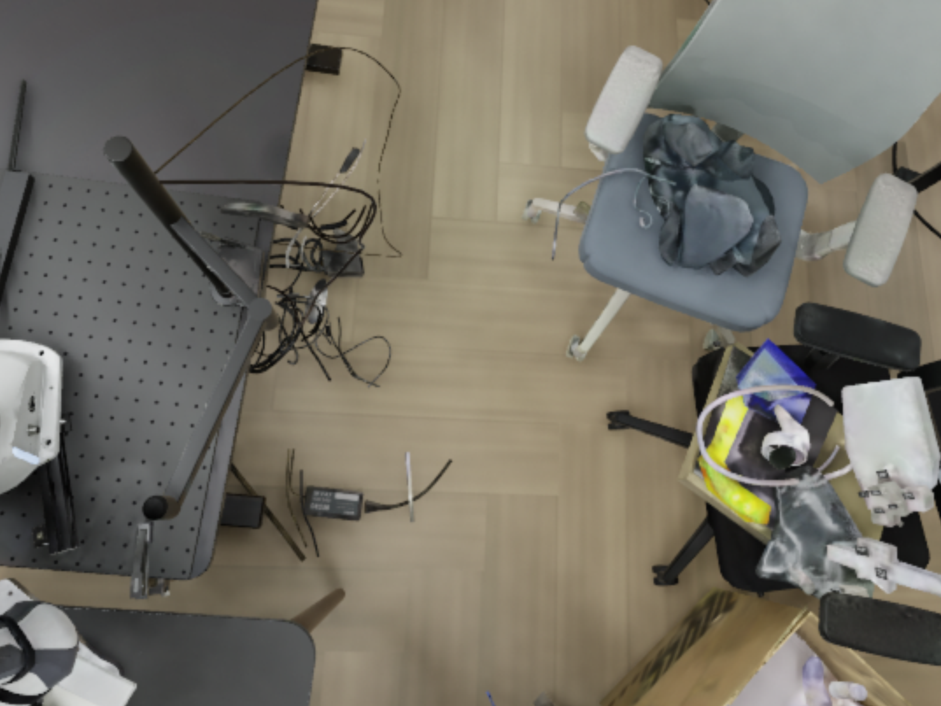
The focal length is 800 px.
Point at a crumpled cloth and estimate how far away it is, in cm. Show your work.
Position in the image: (707, 219)
Edge pixels: (665, 262), (678, 113)
Apparent size = sqrt((678 - 665)^2 + (262 - 113)^2) = 150 px
Physical size: about 32.5 cm
Distance = focal length * physical size / apparent size = 800 * 32.5 / 150 = 173.3 cm
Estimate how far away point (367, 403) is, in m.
2.050
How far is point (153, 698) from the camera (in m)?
1.144
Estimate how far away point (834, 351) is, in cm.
155.1
